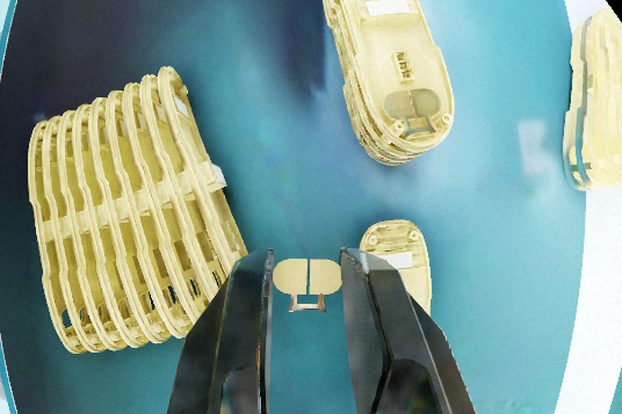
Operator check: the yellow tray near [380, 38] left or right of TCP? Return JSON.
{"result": "right"}
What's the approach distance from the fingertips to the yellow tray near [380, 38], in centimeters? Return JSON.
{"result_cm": 4.6}
